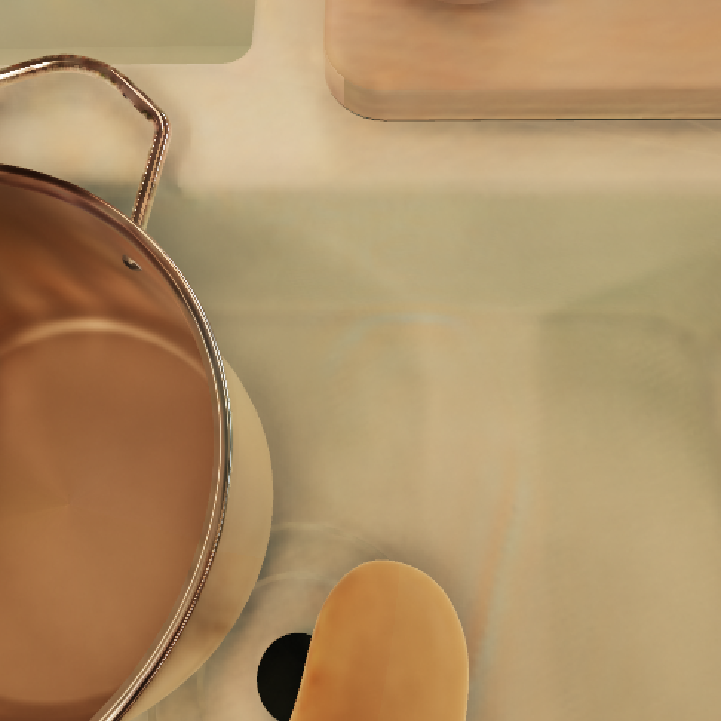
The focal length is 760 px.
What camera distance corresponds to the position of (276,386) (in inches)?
7.05

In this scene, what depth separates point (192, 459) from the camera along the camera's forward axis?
0.17 meters

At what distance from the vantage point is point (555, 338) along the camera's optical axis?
18.0cm

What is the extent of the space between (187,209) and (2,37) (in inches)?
3.25

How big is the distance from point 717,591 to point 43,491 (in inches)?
5.77

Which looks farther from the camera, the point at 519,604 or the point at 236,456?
the point at 519,604

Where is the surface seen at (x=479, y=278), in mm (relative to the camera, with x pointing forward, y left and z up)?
(163, -26, 18)

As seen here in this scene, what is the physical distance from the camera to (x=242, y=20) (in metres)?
0.17

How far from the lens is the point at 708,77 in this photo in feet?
0.40

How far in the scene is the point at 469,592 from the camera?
165 mm

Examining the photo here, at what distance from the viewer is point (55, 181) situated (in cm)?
11.9

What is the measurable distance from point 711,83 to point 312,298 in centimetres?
9.2

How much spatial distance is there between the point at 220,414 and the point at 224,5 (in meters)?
0.11

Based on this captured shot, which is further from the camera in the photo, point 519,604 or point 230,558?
point 519,604

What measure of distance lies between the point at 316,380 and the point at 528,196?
0.07 m

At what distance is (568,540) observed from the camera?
0.548 feet

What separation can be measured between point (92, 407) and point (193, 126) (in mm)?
74

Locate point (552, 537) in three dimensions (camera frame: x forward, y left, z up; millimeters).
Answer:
(167, -42, -38)

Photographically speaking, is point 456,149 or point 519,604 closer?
point 456,149

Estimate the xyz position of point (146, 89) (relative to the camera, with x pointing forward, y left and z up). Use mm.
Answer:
(136, 39, 49)

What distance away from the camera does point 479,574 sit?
0.17 meters
